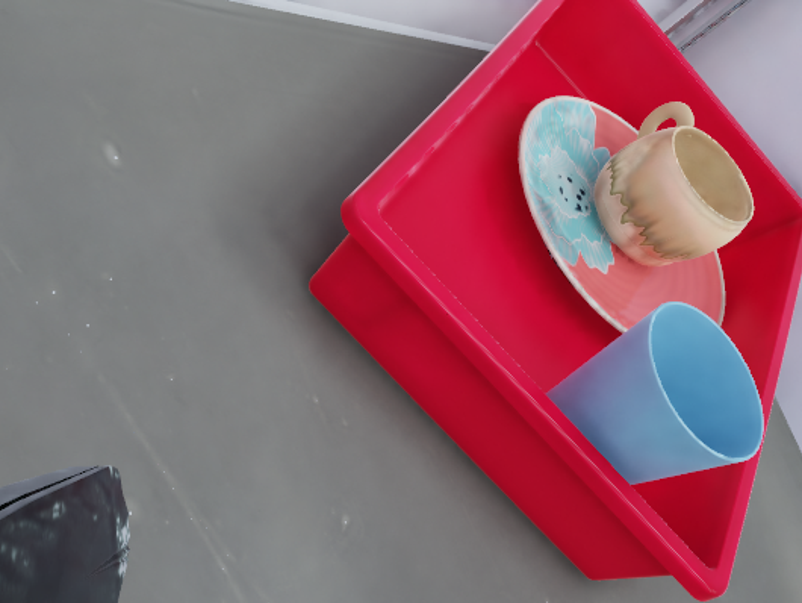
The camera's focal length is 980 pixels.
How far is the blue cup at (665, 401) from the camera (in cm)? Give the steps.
Physical size ≈ 8.1 cm
Edge pixels: (617, 339), (715, 466)
Apparent size = √((715 - 617)² + (466 - 339)²) = 160 px
Depth = focal length · physical size / apparent size = 980 · 8.1 / 160 = 49.6 cm
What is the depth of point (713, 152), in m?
0.74
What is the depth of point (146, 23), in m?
0.57
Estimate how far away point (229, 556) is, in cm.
45.0
